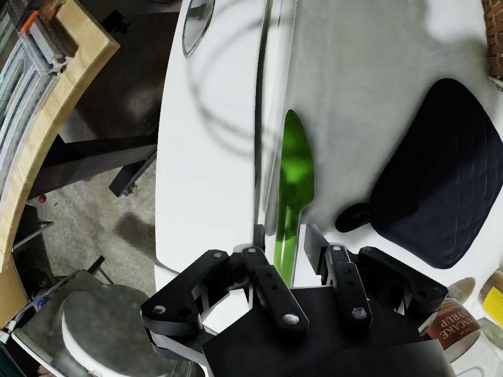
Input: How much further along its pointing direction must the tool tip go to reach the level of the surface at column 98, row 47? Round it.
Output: About 0.09 m.
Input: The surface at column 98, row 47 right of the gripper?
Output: No.
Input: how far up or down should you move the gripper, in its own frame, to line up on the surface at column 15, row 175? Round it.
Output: Up: 0.04 m.
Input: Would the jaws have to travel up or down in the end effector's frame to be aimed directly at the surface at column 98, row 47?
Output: Up.
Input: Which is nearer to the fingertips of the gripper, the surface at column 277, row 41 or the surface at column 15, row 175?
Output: The surface at column 277, row 41.
